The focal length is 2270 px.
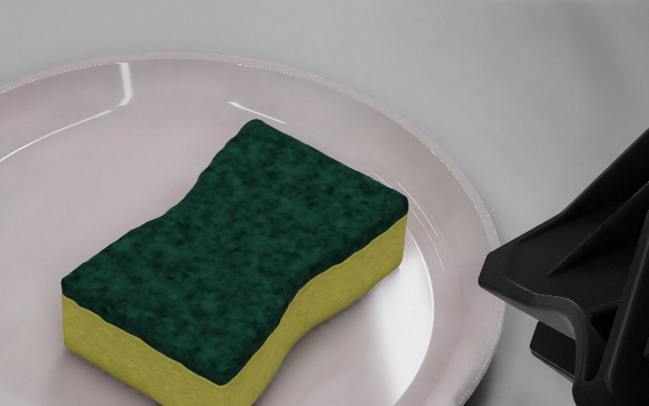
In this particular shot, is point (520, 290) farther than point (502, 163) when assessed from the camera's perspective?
No

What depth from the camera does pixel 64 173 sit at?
685mm

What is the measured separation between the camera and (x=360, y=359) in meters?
0.636

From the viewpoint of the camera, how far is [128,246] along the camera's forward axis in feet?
2.046

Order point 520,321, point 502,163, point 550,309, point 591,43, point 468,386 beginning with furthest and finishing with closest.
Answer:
point 591,43, point 502,163, point 520,321, point 468,386, point 550,309

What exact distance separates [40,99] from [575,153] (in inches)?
6.58

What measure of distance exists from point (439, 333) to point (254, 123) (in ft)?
0.271

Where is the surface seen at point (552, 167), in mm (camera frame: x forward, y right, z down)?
(705, 71, -11)

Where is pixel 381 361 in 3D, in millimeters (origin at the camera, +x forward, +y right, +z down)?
(636, 16, 44)

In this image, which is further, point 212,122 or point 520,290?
point 212,122

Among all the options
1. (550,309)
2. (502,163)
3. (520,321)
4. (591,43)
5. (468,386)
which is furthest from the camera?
(591,43)

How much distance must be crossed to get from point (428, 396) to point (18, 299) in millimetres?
120

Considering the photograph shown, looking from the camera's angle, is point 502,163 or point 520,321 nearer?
point 520,321

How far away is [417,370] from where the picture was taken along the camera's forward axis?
0.634 metres

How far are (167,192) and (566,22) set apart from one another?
0.160 meters

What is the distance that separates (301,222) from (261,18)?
13.5 centimetres

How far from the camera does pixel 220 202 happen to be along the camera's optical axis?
0.638m

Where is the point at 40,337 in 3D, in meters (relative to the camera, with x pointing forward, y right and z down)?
(0.635, -0.080, 0.038)

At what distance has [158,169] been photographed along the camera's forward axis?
689 millimetres

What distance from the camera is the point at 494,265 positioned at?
60.0 centimetres

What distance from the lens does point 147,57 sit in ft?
2.320

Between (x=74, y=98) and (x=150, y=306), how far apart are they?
0.379 ft

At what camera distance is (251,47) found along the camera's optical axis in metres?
0.739
